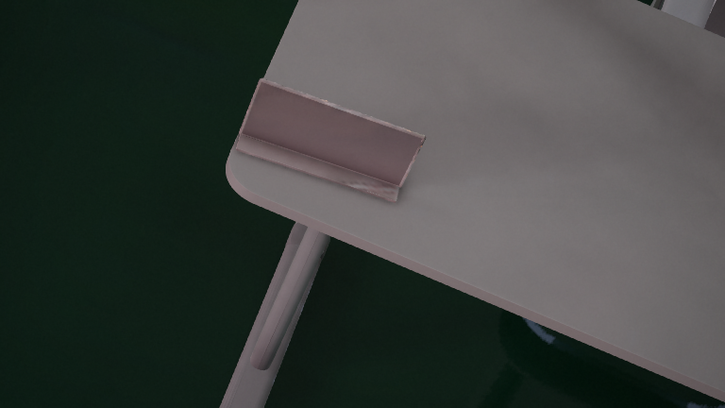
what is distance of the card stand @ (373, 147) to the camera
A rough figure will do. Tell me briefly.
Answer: Around 2.6 m.
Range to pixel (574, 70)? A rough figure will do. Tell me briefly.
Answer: Roughly 2.9 m.
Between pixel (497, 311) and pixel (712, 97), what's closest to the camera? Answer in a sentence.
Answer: It looks like pixel (712, 97) is nearer.
